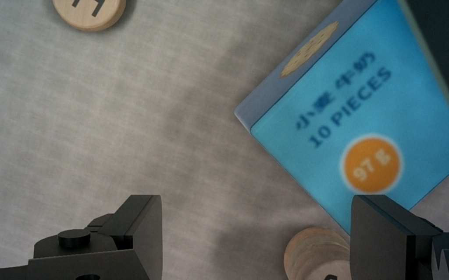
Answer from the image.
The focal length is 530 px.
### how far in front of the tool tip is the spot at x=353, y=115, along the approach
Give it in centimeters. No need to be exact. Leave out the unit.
3

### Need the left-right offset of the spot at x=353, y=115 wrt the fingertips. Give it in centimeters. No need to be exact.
right by 3

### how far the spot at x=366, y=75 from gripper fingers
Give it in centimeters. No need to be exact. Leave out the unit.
6

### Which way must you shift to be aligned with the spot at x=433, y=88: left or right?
right

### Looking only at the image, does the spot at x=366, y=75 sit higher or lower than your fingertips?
higher

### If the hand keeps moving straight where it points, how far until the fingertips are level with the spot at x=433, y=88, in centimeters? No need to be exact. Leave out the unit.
3

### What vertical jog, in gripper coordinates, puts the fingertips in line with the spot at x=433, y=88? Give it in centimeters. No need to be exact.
up by 4

